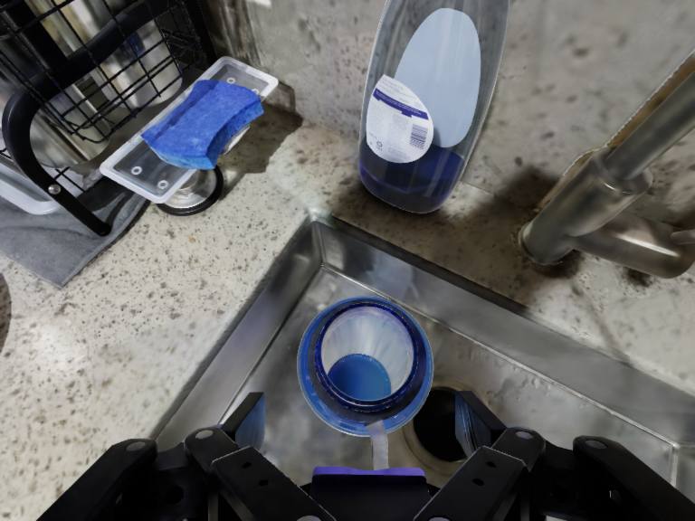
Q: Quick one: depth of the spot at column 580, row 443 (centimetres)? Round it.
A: It's roughly 10 cm from the lens.
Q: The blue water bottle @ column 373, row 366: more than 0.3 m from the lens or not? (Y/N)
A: Y
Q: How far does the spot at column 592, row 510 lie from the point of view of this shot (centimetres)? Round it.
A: 10 cm, roughly.
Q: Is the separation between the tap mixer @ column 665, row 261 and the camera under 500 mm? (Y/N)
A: Y
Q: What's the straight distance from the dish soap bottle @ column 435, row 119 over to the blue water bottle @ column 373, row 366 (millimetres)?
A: Looks like 322 mm.
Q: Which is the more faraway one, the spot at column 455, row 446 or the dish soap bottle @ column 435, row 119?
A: Looks like the spot at column 455, row 446.
